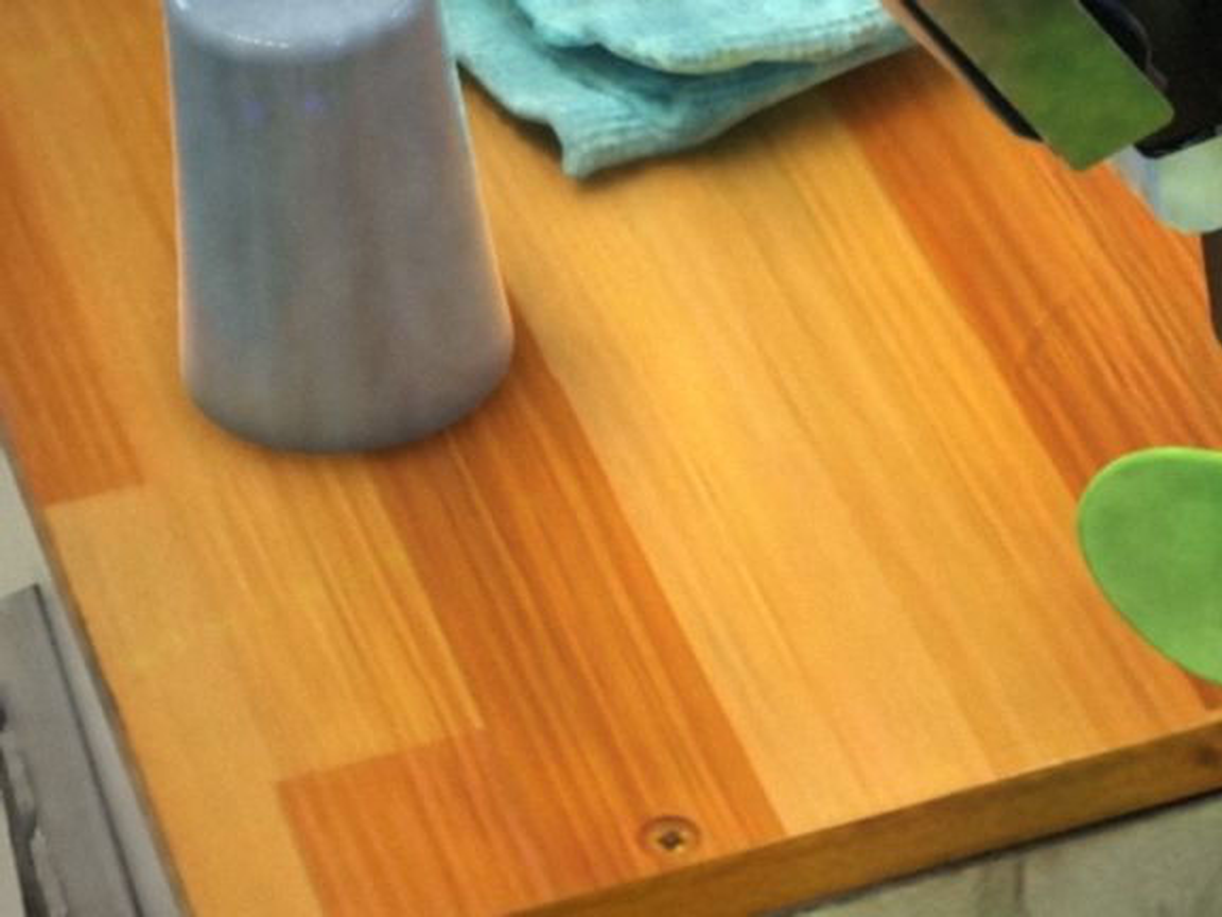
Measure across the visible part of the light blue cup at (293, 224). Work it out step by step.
Actual span ≈ 4.4 cm
Opposite edges: (176, 231), (485, 215)
Span in pixels = √((485 − 176)² + (231 − 215)²) = 309 px
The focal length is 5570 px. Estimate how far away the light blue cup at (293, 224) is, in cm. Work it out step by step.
Depth = focal length × actual span ÷ span in pixels = 5570 × 4.4 ÷ 309 = 79.3 cm
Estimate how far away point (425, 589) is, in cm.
77.0
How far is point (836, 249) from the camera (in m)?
0.828
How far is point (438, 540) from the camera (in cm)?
77.9
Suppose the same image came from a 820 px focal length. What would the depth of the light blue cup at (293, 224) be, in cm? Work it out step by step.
Depth = focal length × actual span ÷ span in pixels = 820 × 4.4 ÷ 309 = 11.7 cm
